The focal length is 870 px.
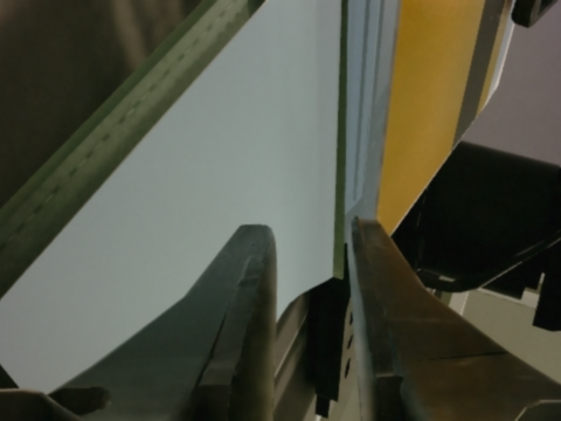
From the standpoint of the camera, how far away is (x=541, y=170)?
37.2 cm

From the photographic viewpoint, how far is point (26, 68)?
0.387ft

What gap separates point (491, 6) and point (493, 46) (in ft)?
0.067

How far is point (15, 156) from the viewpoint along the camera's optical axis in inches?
4.79

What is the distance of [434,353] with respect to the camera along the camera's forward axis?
0.089 meters

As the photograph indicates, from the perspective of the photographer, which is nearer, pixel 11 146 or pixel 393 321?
pixel 393 321

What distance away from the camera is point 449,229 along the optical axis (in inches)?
14.53

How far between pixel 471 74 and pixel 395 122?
4.1 cm

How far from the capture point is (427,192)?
0.371m

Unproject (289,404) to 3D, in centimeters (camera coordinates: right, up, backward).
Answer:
(0.3, -7.6, -34.5)

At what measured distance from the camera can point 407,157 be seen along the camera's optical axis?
18.0cm

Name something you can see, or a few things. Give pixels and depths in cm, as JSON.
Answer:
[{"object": "gold credit card", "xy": [422, 98], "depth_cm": 16.8}]

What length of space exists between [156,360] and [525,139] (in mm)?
699

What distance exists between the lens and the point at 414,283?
0.112 m

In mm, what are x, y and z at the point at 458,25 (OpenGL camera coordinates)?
(33, 35, -164)

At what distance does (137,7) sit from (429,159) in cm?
8.3

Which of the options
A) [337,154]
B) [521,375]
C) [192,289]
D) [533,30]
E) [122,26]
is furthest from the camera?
[533,30]

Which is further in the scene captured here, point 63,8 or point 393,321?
point 63,8
